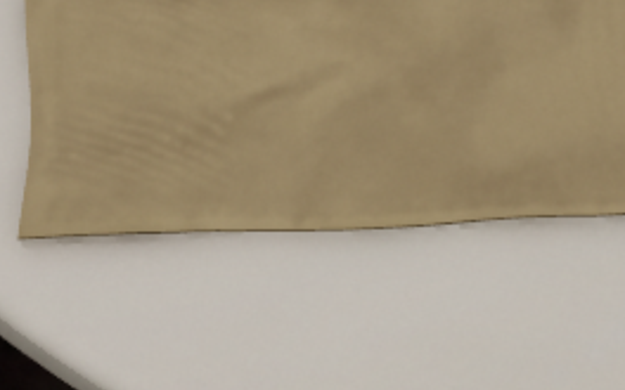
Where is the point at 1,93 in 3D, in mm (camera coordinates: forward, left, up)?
(1265, 69, 22)

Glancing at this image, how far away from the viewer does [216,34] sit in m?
1.267

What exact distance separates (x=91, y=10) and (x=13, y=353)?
771 mm

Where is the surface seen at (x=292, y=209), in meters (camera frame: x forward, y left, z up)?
(1.250, 0.004, -0.003)

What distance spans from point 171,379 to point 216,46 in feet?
0.264

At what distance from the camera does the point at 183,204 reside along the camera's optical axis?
4.099ft

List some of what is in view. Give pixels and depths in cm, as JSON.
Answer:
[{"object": "brown napkin", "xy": [226, 57], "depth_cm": 126.5}]

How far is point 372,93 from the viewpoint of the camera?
1263mm

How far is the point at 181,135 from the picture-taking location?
125.7 cm

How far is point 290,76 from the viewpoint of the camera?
1.264 meters

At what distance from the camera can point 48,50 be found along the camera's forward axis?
1.267 metres

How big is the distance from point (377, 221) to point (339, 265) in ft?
0.043

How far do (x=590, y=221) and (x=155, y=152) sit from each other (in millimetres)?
97

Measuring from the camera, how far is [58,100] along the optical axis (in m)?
1.262

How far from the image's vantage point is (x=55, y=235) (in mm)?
1246
